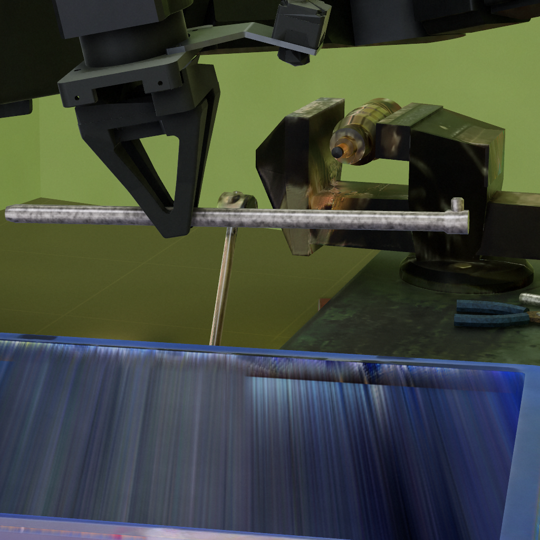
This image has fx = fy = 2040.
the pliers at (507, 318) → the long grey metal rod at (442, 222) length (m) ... 0.82
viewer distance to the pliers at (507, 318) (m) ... 1.89
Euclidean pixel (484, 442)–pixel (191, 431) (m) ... 0.17
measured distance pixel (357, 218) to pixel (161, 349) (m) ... 0.17
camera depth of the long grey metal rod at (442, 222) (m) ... 1.09
